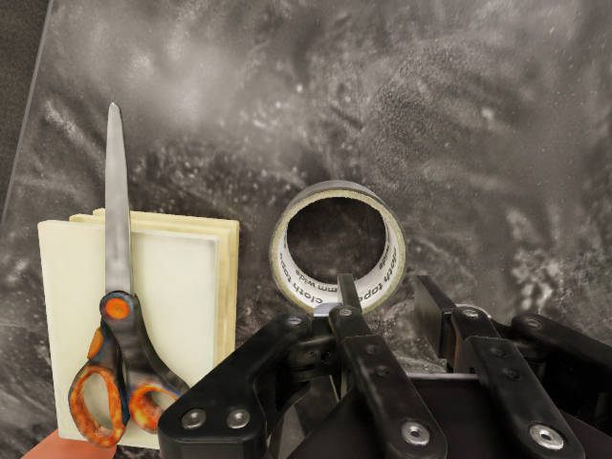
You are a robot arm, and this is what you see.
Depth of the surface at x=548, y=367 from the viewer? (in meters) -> 0.12 meters
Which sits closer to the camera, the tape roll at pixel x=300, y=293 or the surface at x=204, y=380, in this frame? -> the surface at x=204, y=380
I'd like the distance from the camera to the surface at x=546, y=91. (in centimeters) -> 23 centimeters
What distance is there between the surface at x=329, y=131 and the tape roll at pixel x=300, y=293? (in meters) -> 0.12 meters
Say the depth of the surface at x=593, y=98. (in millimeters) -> 225 millimeters
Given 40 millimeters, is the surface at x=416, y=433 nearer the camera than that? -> no
